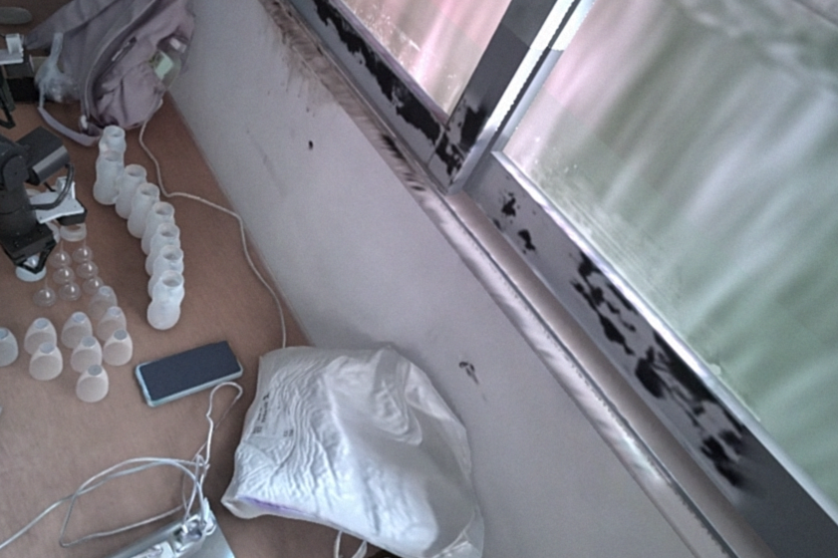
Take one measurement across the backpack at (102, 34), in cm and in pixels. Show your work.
Real size ≈ 30.9 cm
Edge pixels: (70, 2), (162, 95)
Size in pixels = √((162 - 70)² + (95 - 2)²) = 131 px
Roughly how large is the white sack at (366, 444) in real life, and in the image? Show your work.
Real size ≈ 34.5 cm
Edge pixels: (246, 413), (471, 472)
Size in pixels = √((471 - 246)² + (472 - 413)²) = 233 px
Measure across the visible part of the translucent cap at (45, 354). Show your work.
Real size ≈ 6.0 cm
Edge pixels: (45, 341), (45, 380)
Size in pixels = 380 - 341 = 39 px
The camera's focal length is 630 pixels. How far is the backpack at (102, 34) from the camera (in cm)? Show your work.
Distance = focal length · real size / size in pixels = 630 · 30.9 / 131 = 148.6 cm
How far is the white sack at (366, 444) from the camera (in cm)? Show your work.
Distance = focal length · real size / size in pixels = 630 · 34.5 / 233 = 93.3 cm
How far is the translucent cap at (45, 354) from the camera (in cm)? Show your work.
Distance = focal length · real size / size in pixels = 630 · 6.0 / 39 = 96.9 cm
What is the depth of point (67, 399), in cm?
92.2
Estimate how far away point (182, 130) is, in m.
1.487
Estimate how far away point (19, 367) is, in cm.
93.2
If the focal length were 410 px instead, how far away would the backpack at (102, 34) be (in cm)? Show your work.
Distance = focal length · real size / size in pixels = 410 · 30.9 / 131 = 96.7 cm
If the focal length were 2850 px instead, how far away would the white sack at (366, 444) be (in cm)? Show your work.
Distance = focal length · real size / size in pixels = 2850 · 34.5 / 233 = 422.0 cm
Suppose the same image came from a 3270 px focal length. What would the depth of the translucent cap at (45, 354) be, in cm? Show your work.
Distance = focal length · real size / size in pixels = 3270 · 6.0 / 39 = 503.1 cm
